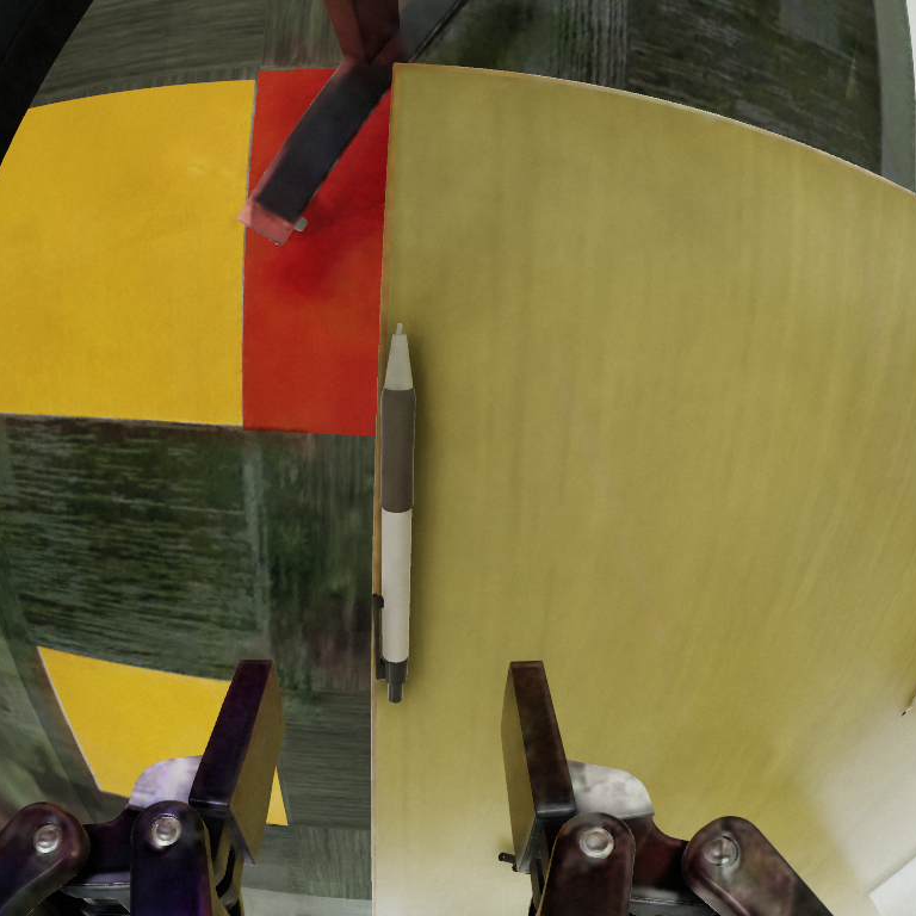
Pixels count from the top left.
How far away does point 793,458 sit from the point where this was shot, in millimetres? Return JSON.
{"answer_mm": 175}
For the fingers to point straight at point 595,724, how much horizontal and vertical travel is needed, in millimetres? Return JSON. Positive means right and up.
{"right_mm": 85, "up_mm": -105}
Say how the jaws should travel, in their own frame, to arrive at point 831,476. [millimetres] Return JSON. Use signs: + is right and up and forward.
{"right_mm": 171, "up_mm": 13, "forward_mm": 78}
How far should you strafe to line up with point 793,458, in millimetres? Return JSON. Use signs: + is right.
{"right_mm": 147}
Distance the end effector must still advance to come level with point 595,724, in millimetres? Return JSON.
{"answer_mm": 75}
